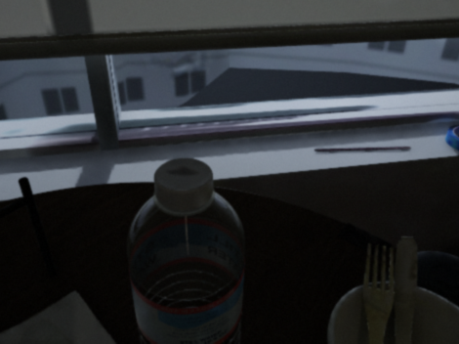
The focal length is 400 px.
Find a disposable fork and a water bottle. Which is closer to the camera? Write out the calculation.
Disposable fork: pixel (376, 317), depth: about 23.5 cm
Water bottle: pixel (165, 243), depth: about 19.2 cm
Comparison: 19.2 < 23.5
Closer: water bottle
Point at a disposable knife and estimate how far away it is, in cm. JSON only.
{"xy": [406, 271], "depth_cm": 24.1}
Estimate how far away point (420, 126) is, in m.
1.033
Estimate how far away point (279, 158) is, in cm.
90.1
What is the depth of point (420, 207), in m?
0.984
